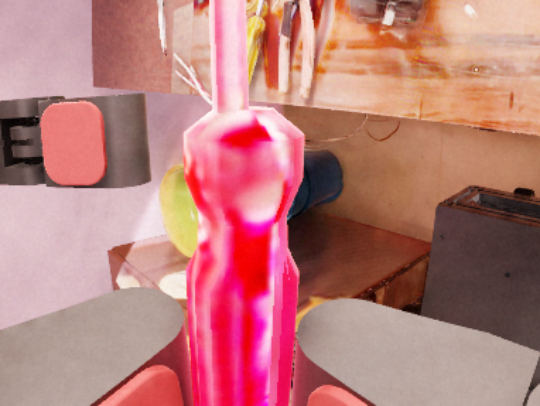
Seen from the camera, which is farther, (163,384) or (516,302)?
(516,302)

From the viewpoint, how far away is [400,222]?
1.29m

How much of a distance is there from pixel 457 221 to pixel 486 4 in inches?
19.07

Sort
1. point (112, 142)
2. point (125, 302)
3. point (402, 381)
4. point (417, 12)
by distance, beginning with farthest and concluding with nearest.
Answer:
1. point (417, 12)
2. point (112, 142)
3. point (125, 302)
4. point (402, 381)

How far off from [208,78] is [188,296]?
0.60 meters

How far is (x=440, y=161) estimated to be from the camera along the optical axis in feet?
3.76

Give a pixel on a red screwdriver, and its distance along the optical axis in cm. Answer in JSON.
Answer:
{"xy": [241, 369], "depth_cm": 8.7}

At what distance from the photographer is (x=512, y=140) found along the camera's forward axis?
3.182 ft

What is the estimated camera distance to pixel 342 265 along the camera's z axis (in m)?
1.11

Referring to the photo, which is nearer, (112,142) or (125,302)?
(125,302)

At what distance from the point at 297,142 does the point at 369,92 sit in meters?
0.39

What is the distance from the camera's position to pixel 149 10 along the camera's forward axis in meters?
0.75

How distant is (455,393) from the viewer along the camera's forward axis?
74mm

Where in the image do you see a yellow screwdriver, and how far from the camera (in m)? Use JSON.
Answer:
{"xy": [255, 30], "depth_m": 0.515}

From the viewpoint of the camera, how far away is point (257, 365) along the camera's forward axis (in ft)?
0.28

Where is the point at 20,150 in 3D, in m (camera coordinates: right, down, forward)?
(-0.116, -0.021, 0.173)

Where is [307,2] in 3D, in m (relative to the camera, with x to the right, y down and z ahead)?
(0.046, -0.234, 0.456)

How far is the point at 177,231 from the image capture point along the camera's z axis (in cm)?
109.8

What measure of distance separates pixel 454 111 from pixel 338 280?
2.340ft
